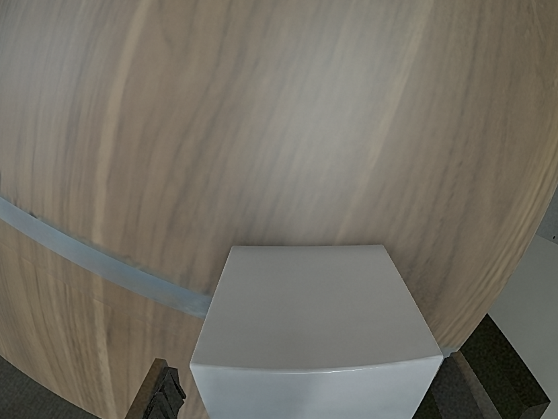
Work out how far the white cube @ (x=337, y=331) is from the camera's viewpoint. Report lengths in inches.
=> 3.0 in
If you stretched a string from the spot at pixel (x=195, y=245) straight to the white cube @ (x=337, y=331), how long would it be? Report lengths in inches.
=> 3.0 in
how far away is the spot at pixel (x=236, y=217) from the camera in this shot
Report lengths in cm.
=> 12.1 cm
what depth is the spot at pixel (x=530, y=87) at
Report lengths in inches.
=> 3.6 in
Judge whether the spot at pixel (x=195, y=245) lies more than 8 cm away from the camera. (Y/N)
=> Y
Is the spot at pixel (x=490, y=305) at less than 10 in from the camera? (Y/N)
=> Y
